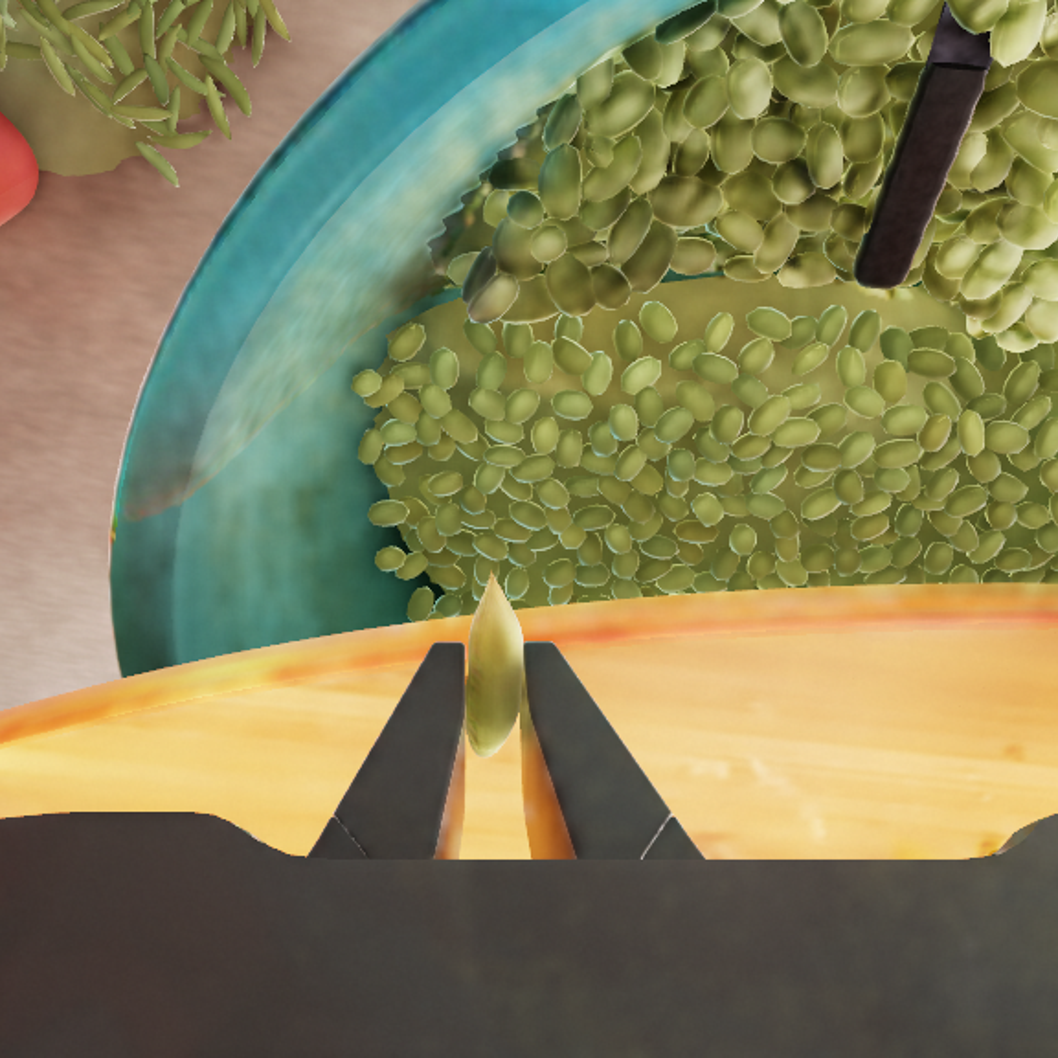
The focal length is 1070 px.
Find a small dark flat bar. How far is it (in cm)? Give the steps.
Pixel: (915, 169)
Edge pixels: (878, 288), (969, 31)
Span in the image = √((969 - 878)² + (288 - 31)²) = 273 px
Actual span ≈ 6.5 cm
Distance = focal length · actual span / span in the image = 1070 · 6.5 / 273 = 25.5 cm
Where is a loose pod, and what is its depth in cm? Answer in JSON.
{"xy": [489, 704], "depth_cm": 13.2}
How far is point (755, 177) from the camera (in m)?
0.287
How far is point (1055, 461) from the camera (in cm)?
33.9
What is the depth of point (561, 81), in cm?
26.0
